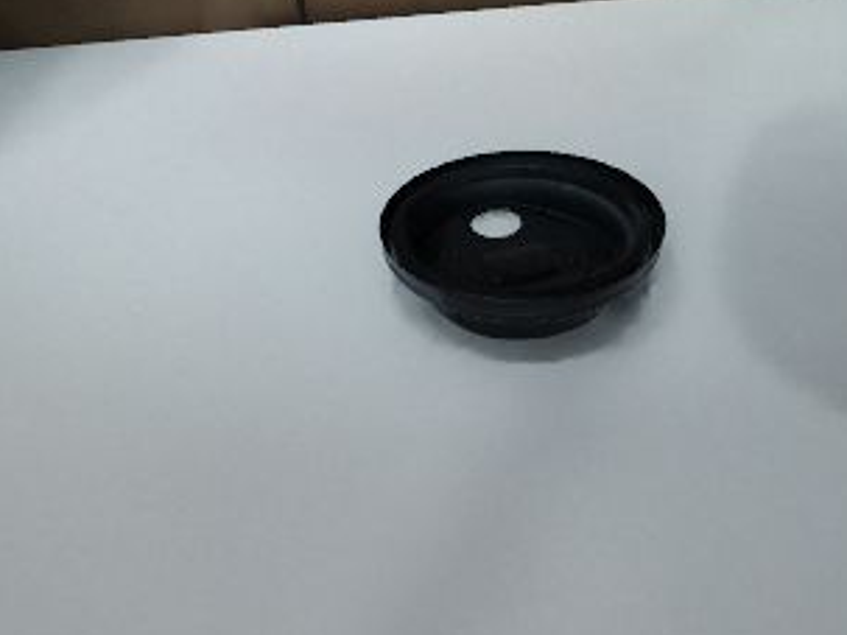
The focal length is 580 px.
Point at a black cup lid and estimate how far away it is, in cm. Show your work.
Position in the image: (613, 247)
Edges: (382, 246), (661, 246)
Size in pixels = 661 − 382 = 279 px
Real size ≈ 8.9 cm
Depth = focal length × real size ÷ size in pixels = 580 × 8.9 ÷ 279 = 18.5 cm
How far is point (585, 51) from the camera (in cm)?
32.6
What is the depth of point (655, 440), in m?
0.15
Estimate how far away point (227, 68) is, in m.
0.36
